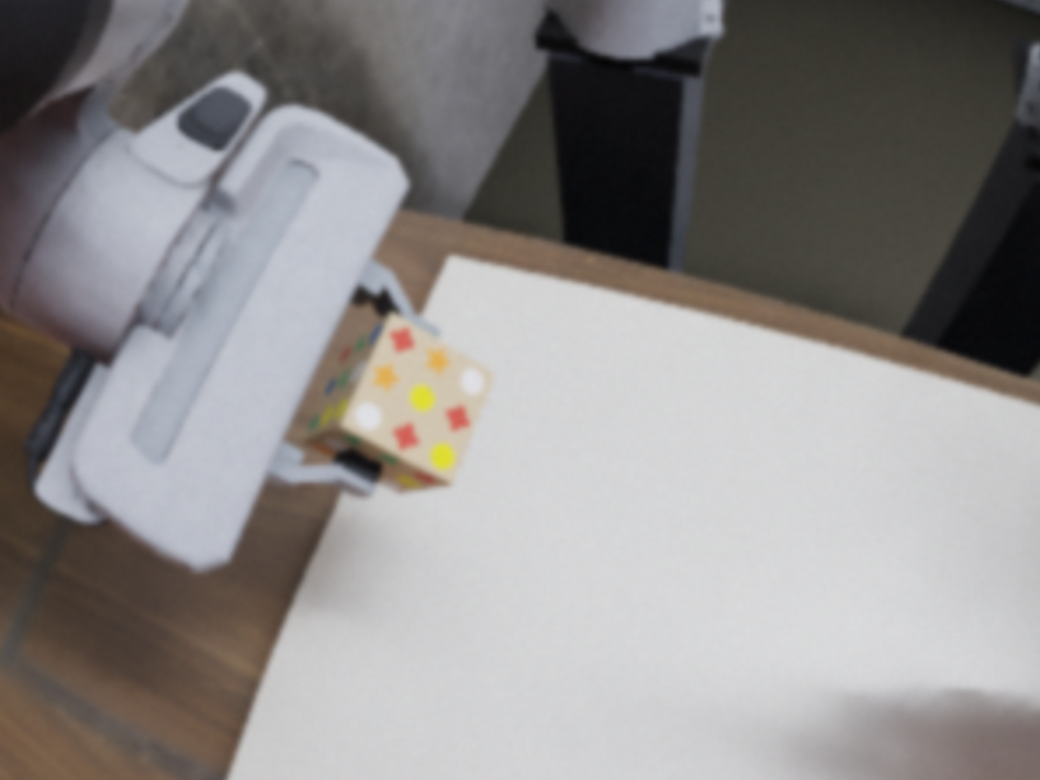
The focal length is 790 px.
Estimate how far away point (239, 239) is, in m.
0.301
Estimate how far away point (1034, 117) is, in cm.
63.0
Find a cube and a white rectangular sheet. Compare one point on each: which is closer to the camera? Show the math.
Cube: at (390, 414), depth ≈ 31.4 cm
White rectangular sheet: at (625, 722), depth ≈ 45.8 cm
Depths: 31.4 < 45.8
Closer to the camera: cube
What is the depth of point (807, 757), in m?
0.436
